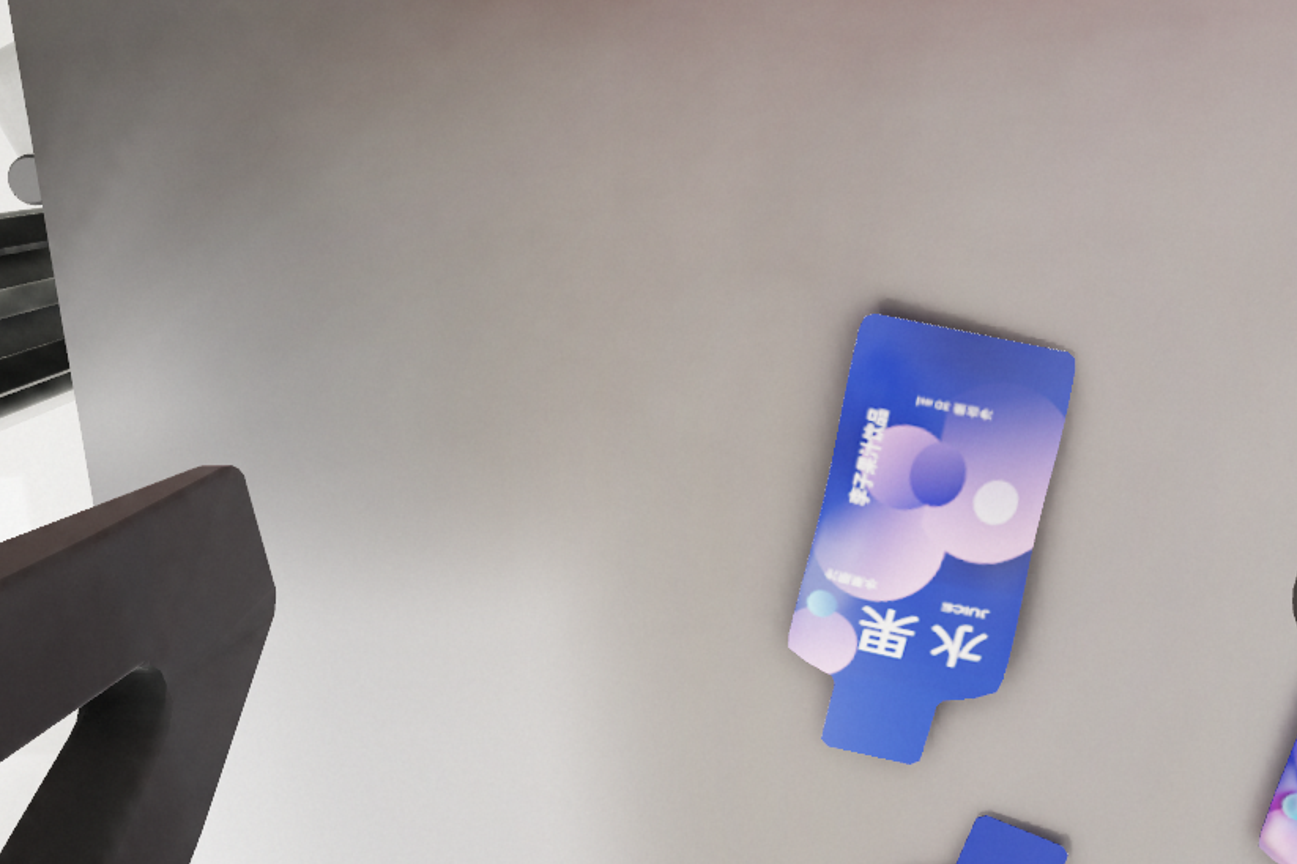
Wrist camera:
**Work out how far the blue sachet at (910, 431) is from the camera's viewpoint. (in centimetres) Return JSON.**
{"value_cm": 31.6}

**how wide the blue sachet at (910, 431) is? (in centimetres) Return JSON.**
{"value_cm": 6.5}

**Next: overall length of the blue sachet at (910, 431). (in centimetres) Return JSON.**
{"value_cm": 13.6}

